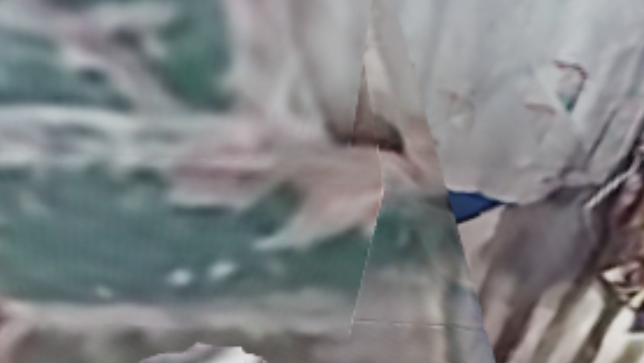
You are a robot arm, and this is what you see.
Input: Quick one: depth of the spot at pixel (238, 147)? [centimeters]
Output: 9.9
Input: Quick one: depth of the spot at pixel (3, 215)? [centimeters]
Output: 10.0
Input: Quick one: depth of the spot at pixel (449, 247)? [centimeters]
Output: 15.5
